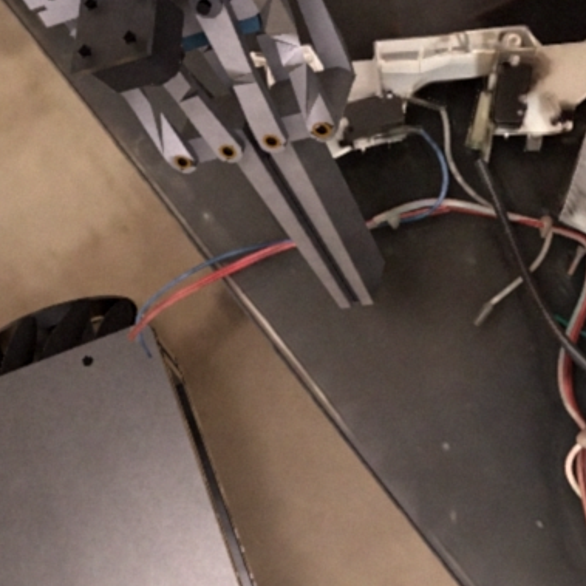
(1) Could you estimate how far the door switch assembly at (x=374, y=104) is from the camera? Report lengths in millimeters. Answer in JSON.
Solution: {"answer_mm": 534}
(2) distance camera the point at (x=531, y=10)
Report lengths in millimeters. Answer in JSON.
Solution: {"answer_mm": 570}
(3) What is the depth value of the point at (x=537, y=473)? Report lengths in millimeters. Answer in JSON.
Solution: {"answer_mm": 514}
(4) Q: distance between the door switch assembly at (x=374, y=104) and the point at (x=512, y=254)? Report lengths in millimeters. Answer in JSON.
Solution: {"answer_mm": 89}
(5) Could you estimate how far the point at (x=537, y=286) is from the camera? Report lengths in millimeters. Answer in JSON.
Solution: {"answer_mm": 512}
